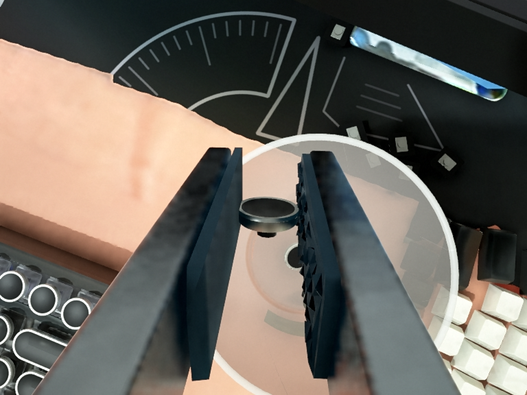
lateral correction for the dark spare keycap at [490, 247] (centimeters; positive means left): -13
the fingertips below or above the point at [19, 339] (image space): above
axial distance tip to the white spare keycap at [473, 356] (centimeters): 6
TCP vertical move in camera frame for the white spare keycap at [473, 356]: down
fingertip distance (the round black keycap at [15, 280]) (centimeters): 17
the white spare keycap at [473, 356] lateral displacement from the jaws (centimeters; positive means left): -11
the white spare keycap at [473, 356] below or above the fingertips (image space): below
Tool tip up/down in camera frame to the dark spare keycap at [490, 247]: down
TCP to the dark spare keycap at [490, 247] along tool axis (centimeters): 9
